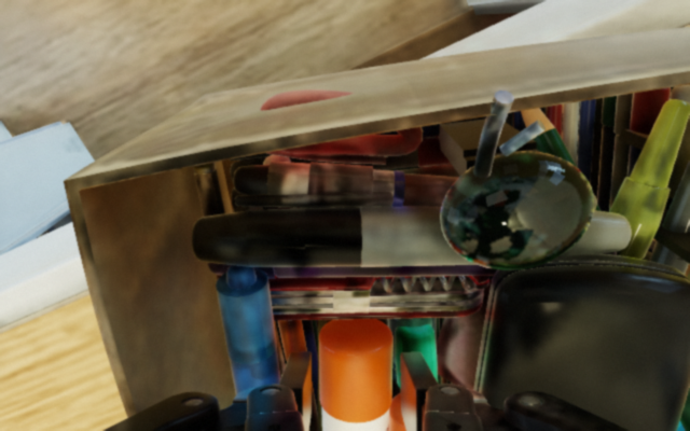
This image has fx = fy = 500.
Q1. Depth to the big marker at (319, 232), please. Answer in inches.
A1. about 5.6 in

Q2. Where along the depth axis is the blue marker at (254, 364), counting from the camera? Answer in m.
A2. about 0.159 m

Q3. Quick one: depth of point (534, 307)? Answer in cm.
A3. about 14.3 cm

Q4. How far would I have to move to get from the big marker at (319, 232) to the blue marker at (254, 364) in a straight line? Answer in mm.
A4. about 51 mm

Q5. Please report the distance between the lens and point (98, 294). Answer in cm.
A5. about 11.3 cm

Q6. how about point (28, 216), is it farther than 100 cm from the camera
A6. no

